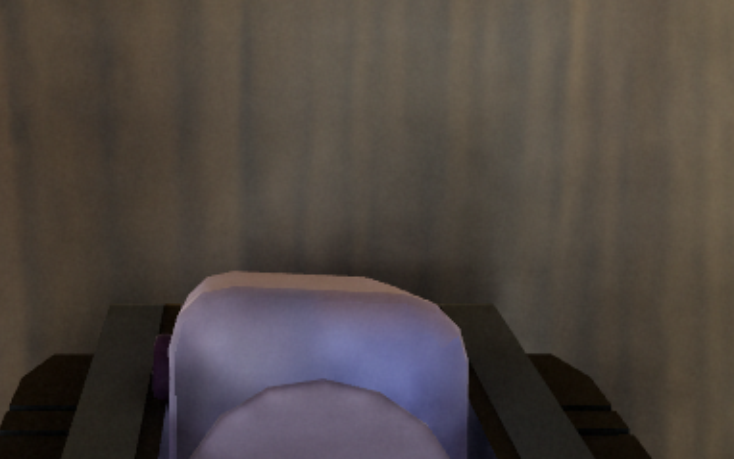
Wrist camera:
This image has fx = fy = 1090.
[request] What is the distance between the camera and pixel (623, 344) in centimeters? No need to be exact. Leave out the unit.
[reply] 12
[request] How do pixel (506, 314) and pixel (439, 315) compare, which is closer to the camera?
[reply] pixel (439, 315)
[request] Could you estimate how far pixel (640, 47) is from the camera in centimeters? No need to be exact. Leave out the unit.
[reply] 12
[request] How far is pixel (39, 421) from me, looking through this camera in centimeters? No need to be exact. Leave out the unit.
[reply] 8
